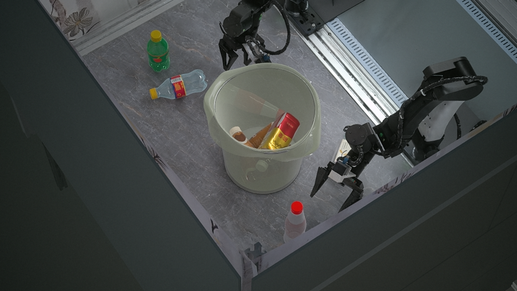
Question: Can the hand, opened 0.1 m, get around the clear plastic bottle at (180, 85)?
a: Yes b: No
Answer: a

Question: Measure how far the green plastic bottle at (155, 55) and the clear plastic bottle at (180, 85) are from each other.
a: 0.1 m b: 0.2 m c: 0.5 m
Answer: a

